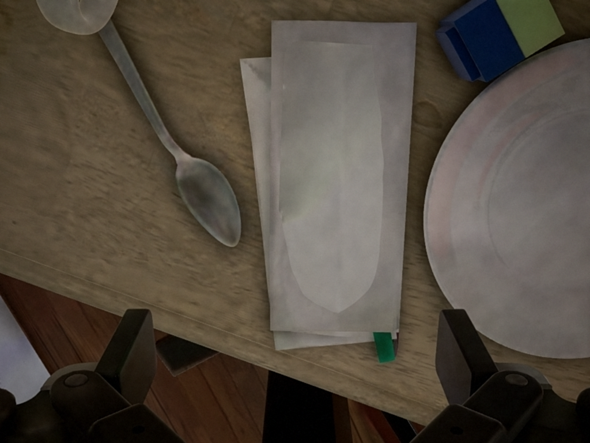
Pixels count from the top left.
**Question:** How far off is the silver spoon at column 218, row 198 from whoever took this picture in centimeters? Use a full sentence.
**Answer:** From the viewpoint of this photo, the silver spoon at column 218, row 198 is 33.0 cm away.

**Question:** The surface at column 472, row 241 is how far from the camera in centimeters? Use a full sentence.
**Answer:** The surface at column 472, row 241 lies at roughly 33.2 cm from the camera.

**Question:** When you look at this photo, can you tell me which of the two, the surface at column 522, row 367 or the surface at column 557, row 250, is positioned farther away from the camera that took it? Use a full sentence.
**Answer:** Looking at the surface at column 522, row 367 and the surface at column 557, row 250, the one further back is the surface at column 557, row 250.

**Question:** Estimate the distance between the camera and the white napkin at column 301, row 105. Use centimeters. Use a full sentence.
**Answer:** Along the camera's viewing axis, the white napkin at column 301, row 105 is 31.3 cm out.

